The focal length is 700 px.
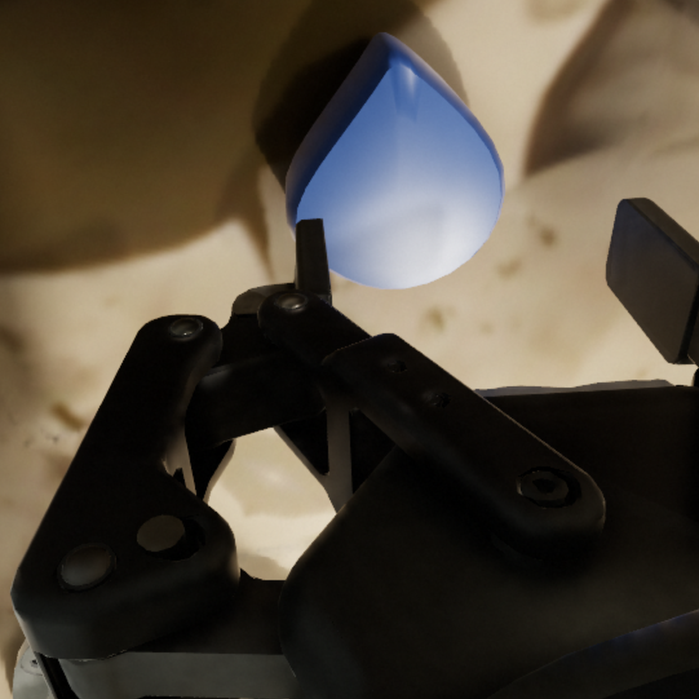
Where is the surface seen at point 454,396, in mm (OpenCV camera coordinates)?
(13, 6, 90)

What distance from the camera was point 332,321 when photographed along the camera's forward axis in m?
0.114

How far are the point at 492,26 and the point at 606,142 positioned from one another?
56 mm

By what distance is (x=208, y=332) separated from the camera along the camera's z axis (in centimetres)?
11.3

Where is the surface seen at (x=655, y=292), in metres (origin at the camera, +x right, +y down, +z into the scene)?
(0.062, -0.012, 0.147)

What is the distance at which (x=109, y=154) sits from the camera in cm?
21.7

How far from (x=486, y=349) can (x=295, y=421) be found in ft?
0.528

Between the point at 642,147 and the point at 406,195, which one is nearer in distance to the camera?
the point at 406,195

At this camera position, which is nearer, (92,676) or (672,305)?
(92,676)

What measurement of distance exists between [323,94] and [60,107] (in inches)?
3.18

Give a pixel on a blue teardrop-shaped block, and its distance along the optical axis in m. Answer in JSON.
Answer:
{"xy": [384, 190], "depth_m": 0.198}

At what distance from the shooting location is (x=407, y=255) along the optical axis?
0.692 ft

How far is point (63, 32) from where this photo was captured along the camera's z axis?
196 mm

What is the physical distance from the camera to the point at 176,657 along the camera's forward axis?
76 mm

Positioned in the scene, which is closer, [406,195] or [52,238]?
[406,195]

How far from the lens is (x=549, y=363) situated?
0.283 m

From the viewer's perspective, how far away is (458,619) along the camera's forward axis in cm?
7.1

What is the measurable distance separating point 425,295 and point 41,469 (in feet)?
0.580
